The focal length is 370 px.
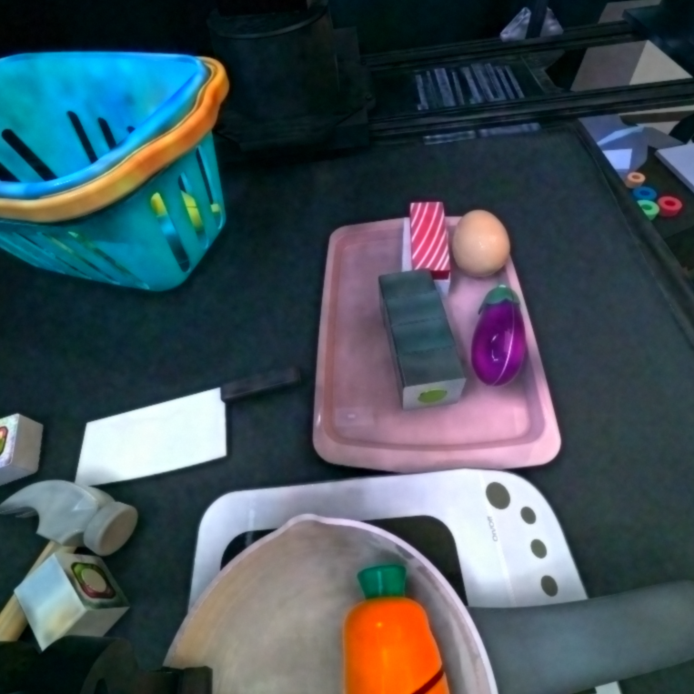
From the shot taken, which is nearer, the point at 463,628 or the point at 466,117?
the point at 463,628

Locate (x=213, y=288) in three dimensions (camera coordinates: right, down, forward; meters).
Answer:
(-0.119, -0.052, 0.332)

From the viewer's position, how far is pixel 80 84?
33.7cm

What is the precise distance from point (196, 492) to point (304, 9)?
1.428 ft

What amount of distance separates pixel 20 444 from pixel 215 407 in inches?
5.04

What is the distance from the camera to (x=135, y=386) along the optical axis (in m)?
0.285

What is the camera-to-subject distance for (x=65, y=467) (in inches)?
10.04

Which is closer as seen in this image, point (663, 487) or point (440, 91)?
point (663, 487)

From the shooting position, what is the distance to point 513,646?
135 mm

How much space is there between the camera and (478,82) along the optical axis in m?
0.486

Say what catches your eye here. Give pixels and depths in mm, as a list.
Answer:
- toy basket (116,92): 332 mm
- toy cleaver (179,434): 253 mm
- toy eggplant (503,358): 229 mm
- toy carrot (371,638): 130 mm
- white sushi slice (65,601): 178 mm
- toy hammer (95,513): 210 mm

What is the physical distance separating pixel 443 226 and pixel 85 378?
305mm

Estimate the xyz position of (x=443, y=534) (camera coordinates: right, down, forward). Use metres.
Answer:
(0.046, 0.090, 0.180)

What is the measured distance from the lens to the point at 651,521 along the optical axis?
0.202 meters

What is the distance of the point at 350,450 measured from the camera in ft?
0.751

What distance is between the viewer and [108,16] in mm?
504

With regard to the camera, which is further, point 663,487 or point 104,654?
point 663,487

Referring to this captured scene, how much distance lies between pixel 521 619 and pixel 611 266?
27.4 centimetres
